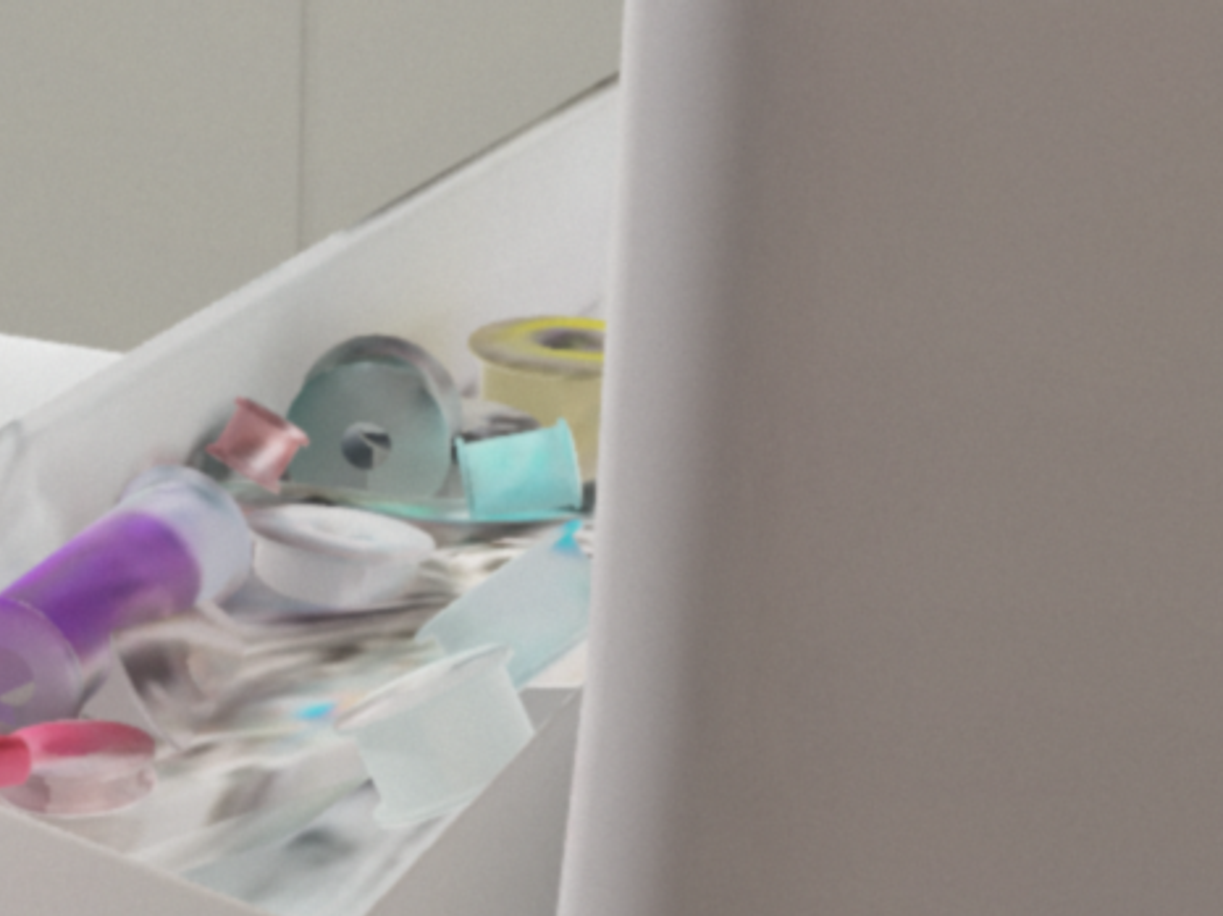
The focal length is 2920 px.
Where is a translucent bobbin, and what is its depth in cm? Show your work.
Location: (418, 772)
Edges: (367, 770), (519, 701)
Size in pixels = √((519 − 367)² + (770 − 701)²) = 167 px
Physical size ≈ 1.5 cm
Depth = focal length × physical size ÷ size in pixels = 2920 × 1.5 ÷ 167 = 26.2 cm
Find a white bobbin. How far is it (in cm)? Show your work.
Location: (339, 573)
Edges: (254, 549), (416, 563)
Size in pixels = √((416 − 254)² + (563 − 549)²) = 163 px
Physical size ≈ 1.7 cm
Depth = focal length × physical size ÷ size in pixels = 2920 × 1.7 ÷ 163 = 30.5 cm
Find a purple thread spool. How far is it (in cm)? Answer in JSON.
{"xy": [145, 539], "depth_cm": 28.4}
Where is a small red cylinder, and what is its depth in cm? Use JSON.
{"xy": [261, 447], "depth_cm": 31.6}
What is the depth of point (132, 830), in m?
0.259
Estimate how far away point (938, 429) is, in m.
0.104
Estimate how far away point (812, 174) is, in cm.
10.2
